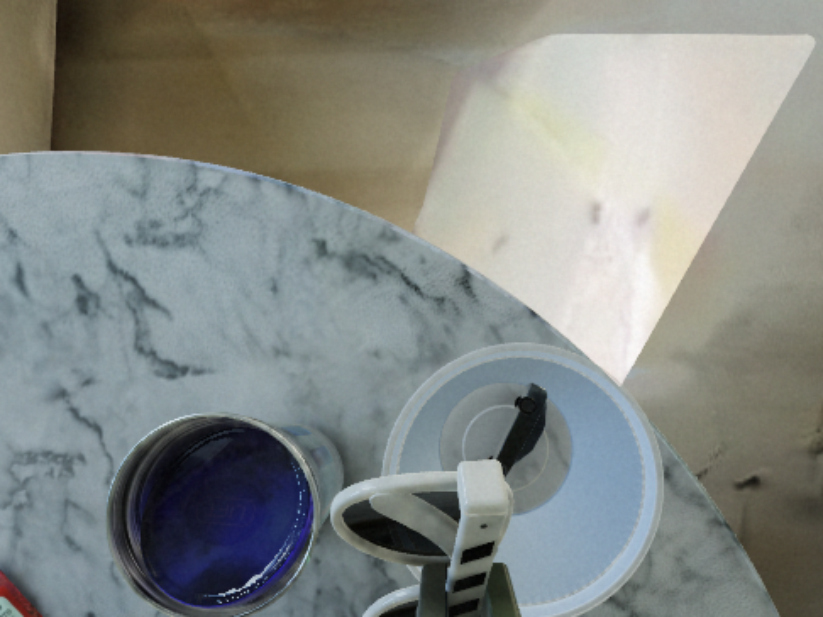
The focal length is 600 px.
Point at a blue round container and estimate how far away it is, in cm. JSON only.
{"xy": [207, 531], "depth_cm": 28.2}
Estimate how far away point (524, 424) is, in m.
0.35
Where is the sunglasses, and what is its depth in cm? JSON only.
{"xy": [432, 509], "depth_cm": 13.2}
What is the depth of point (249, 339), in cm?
39.5
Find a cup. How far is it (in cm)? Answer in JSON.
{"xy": [124, 505], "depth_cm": 28.3}
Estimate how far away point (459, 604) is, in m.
0.14
